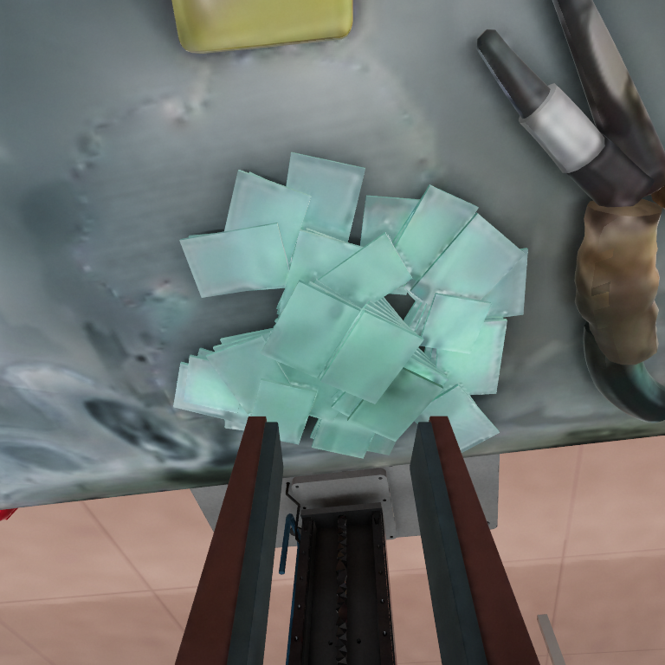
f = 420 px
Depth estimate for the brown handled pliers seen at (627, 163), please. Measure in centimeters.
12.0

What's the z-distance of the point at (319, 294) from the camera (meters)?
0.144

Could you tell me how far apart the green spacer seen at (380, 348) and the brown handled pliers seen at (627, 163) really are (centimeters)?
9.1

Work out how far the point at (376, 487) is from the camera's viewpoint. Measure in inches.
29.3

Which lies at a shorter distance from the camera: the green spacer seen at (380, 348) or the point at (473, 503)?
point at (473, 503)

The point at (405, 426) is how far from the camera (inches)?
7.0

